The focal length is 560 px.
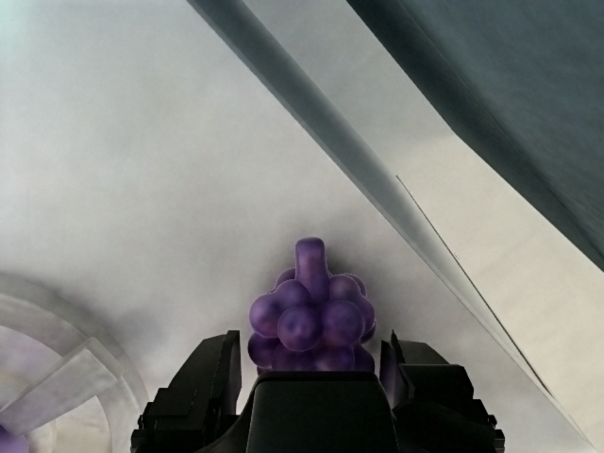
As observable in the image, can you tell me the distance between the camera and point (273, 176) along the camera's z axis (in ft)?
0.640

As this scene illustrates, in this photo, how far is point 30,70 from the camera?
0.604 ft

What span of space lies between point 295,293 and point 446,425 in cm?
6.1

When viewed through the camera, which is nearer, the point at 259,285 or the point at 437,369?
the point at 437,369

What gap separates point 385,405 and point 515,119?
120mm

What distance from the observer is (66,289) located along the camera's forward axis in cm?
20.9

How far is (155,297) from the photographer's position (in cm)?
21.0

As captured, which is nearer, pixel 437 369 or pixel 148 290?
pixel 437 369

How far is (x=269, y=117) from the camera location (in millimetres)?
189

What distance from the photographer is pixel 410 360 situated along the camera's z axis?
0.169m

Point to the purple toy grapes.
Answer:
[303, 314]

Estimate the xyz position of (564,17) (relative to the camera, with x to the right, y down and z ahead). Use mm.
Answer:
(38, -30, 81)

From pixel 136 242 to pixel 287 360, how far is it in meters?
0.073

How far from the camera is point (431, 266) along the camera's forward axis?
0.211 m

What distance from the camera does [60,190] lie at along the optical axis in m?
0.197

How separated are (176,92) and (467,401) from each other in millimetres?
131

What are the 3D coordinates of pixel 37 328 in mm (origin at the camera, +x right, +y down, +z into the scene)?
(-96, 37, 203)

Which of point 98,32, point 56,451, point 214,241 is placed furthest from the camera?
point 56,451
